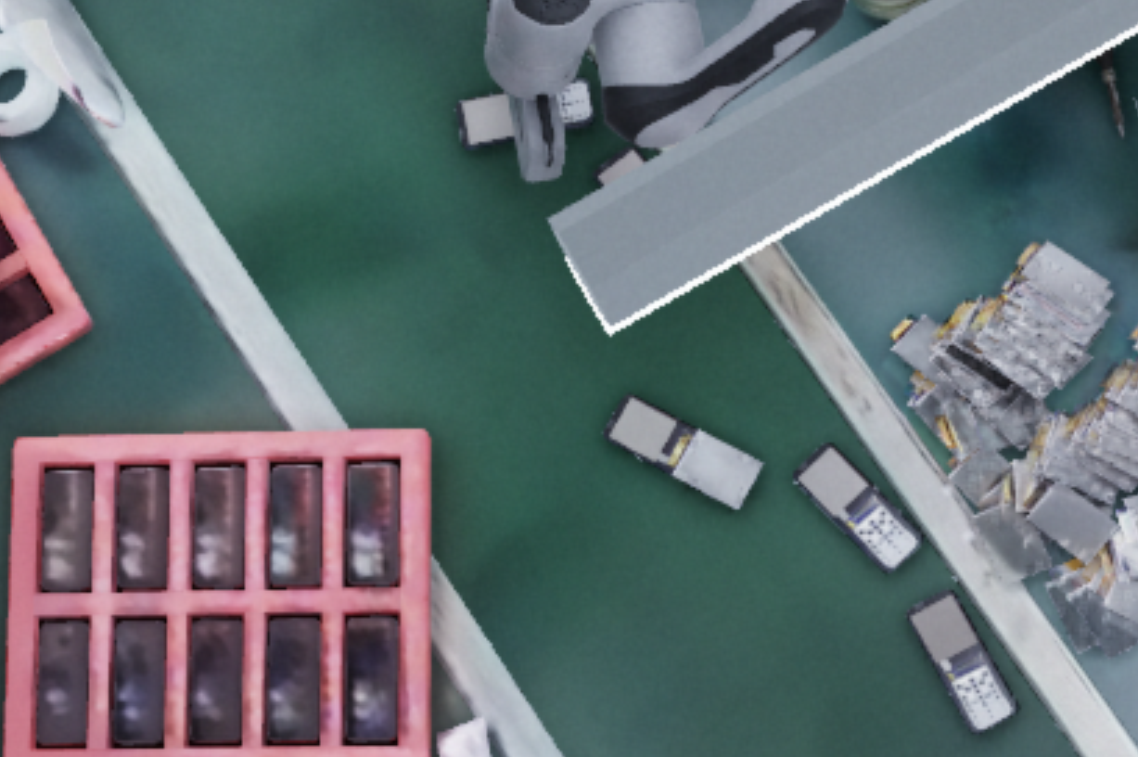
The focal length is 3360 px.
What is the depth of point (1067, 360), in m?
3.096
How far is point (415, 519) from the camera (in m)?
3.127
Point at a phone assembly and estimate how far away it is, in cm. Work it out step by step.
Location: (861, 502)
Endpoints: (810, 457), (907, 558)
Apparent size = √((907 - 810)² + (558 - 457)²) = 140 px
Actual size ≈ 13.0 cm
Distance = focal length × actual size / apparent size = 3360 × 13.0 / 140 = 312.0 cm
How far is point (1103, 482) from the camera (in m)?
3.072
